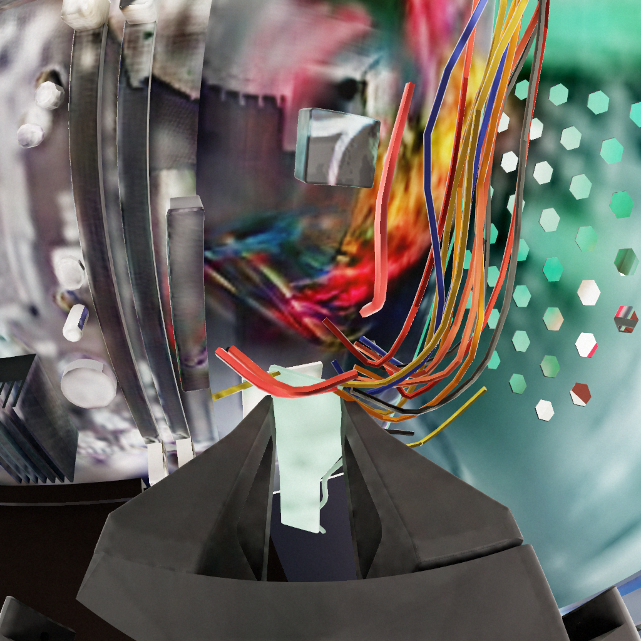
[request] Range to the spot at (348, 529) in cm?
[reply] 18.1
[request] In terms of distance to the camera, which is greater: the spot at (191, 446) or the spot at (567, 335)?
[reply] spot at (191, 446)
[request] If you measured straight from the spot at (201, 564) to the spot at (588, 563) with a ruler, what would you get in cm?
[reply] 13.5
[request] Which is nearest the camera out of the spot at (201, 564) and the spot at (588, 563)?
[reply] spot at (201, 564)
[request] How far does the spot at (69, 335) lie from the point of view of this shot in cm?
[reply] 6.7
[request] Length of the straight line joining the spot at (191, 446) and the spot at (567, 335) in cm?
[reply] 14.3
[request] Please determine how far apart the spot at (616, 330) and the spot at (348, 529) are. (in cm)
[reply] 19.0
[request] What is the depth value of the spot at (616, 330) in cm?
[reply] 6.8
